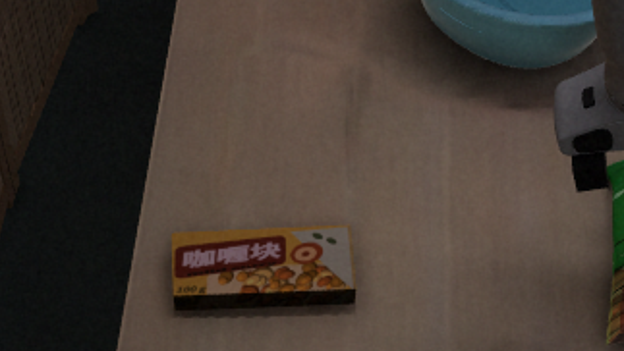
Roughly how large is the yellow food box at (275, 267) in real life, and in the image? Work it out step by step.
True size ≈ 15.2 cm
Edges: (172, 272), (354, 264)
Size in pixels = √((354 - 172)² + (272 - 264)²) = 182 px
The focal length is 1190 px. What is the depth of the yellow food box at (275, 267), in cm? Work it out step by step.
Distance = focal length × true size / size in pixels = 1190 × 15.2 / 182 = 99.4 cm
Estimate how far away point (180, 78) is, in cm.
114.1
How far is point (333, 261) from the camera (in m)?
1.01
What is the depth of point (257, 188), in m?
1.08
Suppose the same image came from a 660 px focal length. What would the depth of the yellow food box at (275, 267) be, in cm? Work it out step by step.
Distance = focal length × true size / size in pixels = 660 × 15.2 / 182 = 55.1 cm
